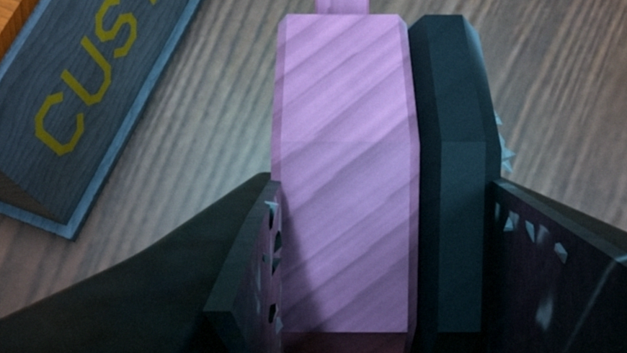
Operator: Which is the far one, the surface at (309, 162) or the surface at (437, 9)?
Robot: the surface at (437, 9)
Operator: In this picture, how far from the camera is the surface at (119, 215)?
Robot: 33.2cm
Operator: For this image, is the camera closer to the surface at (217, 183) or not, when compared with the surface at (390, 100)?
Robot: no
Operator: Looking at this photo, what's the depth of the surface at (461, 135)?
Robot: 6.6cm
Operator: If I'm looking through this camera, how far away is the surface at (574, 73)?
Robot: 32.9cm
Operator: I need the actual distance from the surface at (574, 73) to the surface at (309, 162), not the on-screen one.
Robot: 29.5cm
